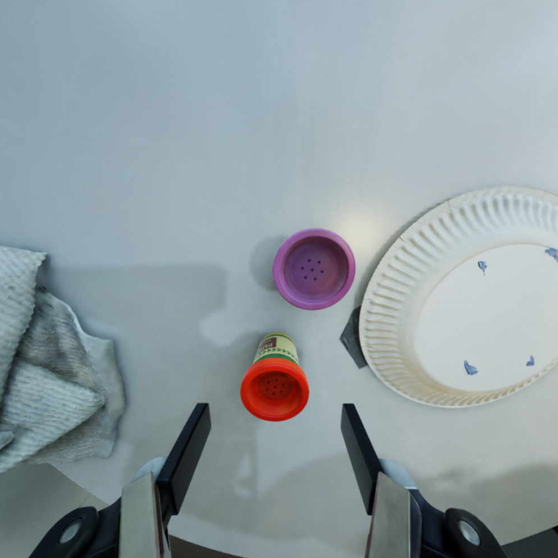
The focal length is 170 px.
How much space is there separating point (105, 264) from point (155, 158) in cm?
10.7

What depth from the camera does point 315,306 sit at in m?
0.11

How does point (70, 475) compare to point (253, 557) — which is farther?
point (253, 557)

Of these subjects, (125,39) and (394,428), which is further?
(394,428)

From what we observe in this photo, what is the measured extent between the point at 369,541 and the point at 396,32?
27.1 cm

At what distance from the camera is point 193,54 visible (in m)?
0.13

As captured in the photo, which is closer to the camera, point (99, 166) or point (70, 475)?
point (99, 166)

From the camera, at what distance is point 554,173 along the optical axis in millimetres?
135

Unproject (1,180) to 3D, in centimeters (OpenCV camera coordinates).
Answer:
(-23.4, -8.3, 15.0)

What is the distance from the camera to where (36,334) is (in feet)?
0.52

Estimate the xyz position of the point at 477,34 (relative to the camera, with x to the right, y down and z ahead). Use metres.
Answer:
(0.141, -0.173, 0.119)

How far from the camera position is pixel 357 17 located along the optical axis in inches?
4.71

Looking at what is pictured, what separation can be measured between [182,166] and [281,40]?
0.376 feet

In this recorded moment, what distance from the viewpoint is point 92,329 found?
0.18 metres

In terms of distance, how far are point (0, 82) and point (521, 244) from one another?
1.369 ft

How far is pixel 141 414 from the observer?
0.20m

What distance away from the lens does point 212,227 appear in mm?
153
